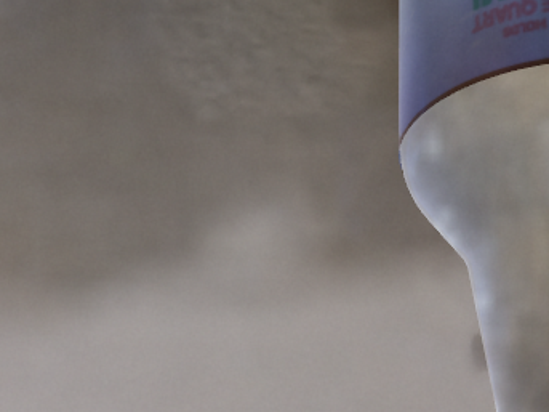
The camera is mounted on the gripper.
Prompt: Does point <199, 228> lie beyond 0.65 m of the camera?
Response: No

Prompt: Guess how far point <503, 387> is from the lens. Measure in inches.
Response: 6.7

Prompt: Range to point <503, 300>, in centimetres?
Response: 17.2

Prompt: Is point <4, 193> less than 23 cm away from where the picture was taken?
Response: No

